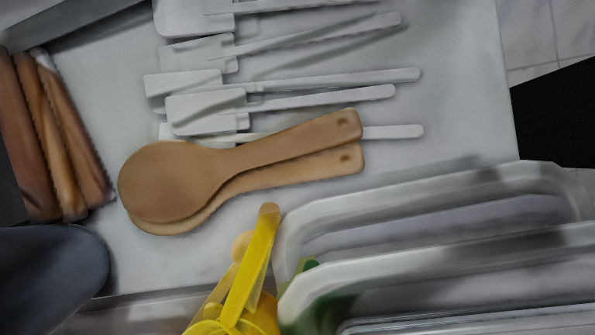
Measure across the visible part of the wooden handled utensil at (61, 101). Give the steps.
Actual span ~ 16.9 cm
Edges: (39, 46), (102, 204)
Apparent span = sqrt((102 - 39)**2 + (204 - 46)**2) = 170 px
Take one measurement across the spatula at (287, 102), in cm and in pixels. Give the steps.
Actual span ~ 20.8 cm
Edges: (167, 117), (395, 90)
Apparent span = sqrt((395 - 167)**2 + (117 - 90)**2) = 230 px
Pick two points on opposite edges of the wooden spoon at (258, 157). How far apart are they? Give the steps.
Actual span ~ 23.0 cm
Edges: (118, 193), (363, 132)
Apparent span = sqrt((363 - 118)**2 + (193 - 132)**2) = 252 px
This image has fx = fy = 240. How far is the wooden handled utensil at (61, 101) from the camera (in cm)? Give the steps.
Depth = focal length * actual span / apparent span = 240 * 16.9 / 170 = 23.9 cm
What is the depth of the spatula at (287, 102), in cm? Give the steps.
Depth = focal length * actual span / apparent span = 240 * 20.8 / 230 = 21.7 cm
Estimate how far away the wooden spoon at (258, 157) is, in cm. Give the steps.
Depth = focal length * actual span / apparent span = 240 * 23.0 / 252 = 21.9 cm
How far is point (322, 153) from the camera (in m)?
0.223
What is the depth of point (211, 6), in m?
0.223
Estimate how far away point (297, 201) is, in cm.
23.3
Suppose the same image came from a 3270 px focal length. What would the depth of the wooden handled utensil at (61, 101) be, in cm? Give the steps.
Depth = focal length * actual span / apparent span = 3270 * 16.9 / 170 = 325.1 cm
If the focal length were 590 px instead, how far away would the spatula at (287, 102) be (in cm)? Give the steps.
Depth = focal length * actual span / apparent span = 590 * 20.8 / 230 = 53.4 cm
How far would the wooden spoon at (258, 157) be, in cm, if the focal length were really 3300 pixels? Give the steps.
Depth = focal length * actual span / apparent span = 3300 * 23.0 / 252 = 301.2 cm
